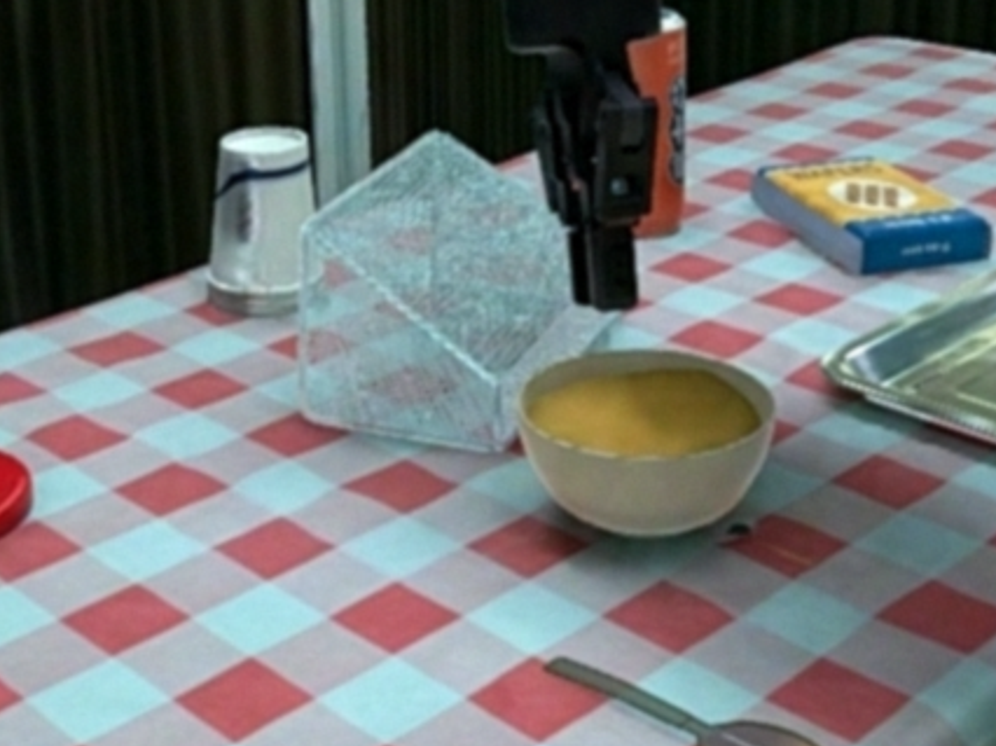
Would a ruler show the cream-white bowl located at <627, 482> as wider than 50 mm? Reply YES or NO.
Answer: YES
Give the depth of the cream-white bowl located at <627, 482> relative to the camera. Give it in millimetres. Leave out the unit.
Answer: 758
